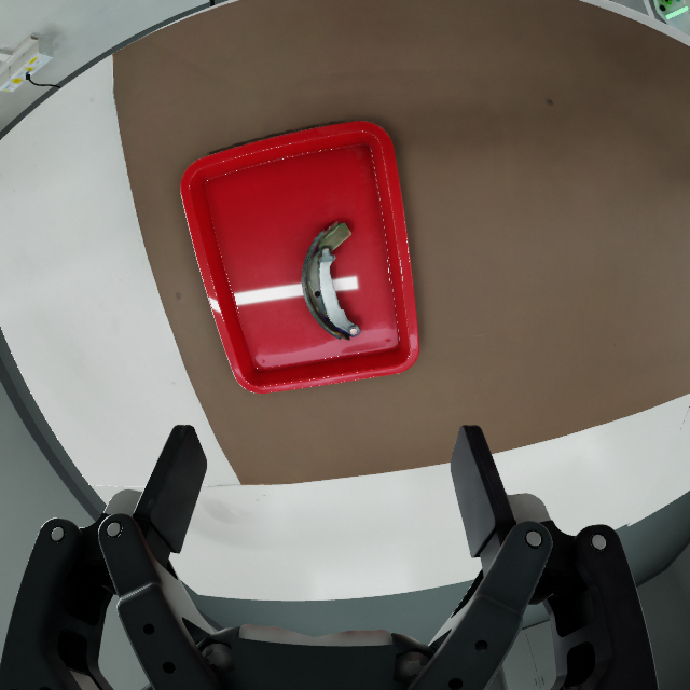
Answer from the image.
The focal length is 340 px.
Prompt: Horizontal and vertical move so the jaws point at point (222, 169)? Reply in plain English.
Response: Approximately 14.6 cm to the left and 7.9 cm up.

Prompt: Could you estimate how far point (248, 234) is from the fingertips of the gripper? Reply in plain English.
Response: 36.4 cm.

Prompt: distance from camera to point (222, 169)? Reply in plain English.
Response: About 36.9 cm from the camera.

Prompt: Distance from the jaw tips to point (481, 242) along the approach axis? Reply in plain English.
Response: 34.7 cm from the fingertips.

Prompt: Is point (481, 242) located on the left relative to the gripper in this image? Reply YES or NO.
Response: NO.

